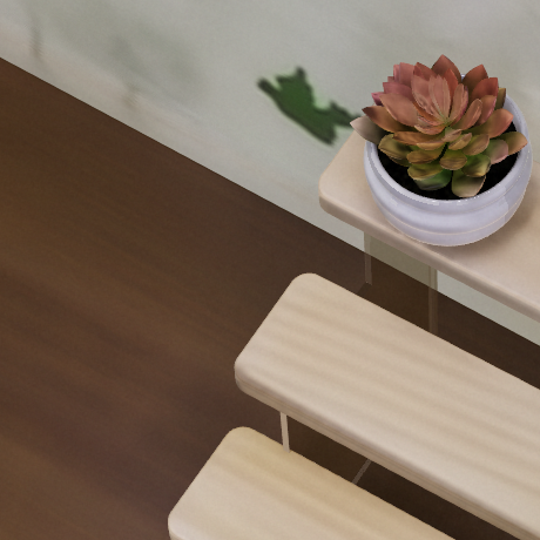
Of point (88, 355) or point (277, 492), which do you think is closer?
point (277, 492)

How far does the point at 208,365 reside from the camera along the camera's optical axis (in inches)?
58.22

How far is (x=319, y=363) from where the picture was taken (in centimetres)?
131.0

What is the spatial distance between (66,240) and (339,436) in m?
0.25

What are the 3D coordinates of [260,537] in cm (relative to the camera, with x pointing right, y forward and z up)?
(-0.4, 132.4, -10.1)

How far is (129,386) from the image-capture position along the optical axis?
1475 mm

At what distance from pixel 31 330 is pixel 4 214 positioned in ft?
0.20

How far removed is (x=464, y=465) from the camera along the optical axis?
50.63 inches

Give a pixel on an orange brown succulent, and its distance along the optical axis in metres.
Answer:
(427,135), 1.250 metres

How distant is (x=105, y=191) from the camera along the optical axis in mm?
1525

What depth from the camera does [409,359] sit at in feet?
4.30

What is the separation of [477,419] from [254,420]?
18.8 cm

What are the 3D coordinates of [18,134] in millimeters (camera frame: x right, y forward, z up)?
(-110, 1542, 59)

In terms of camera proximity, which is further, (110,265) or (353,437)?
(110,265)

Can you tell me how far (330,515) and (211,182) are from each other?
24.2 cm

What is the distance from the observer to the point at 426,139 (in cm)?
124.8

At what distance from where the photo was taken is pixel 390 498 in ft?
4.74
